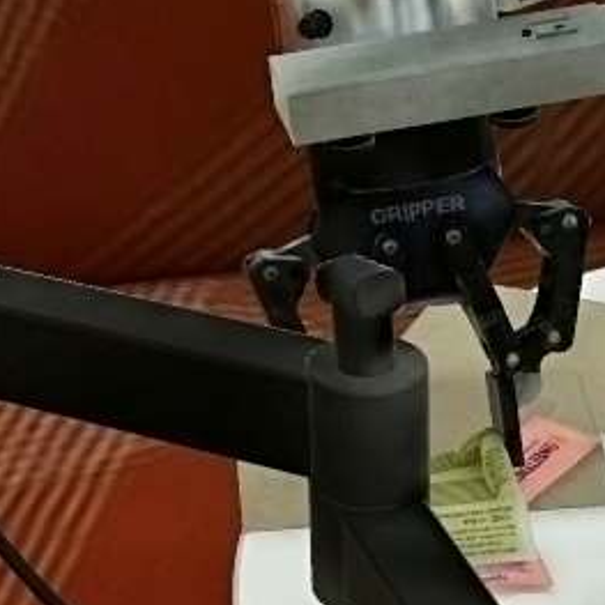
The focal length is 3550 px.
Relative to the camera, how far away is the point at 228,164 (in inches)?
89.48

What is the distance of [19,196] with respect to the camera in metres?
2.248

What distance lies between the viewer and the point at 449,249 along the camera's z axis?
4.639 ft

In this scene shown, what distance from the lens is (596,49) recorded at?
4.352 feet

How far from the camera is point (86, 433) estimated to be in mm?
2113

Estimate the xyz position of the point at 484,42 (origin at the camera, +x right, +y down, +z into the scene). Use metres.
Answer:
(0.068, -0.097, 1.336)

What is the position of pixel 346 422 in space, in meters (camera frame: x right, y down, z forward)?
(0.008, 0.023, 0.681)

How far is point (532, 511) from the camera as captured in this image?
154.5 centimetres

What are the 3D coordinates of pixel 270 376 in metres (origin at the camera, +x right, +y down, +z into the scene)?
(-0.006, 0.014, 0.690)

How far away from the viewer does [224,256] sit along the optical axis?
2.297 metres

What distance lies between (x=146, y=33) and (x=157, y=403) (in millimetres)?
1538

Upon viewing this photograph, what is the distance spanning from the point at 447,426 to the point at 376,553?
926 millimetres

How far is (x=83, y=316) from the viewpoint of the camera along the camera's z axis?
712 mm

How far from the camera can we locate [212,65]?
7.374 feet
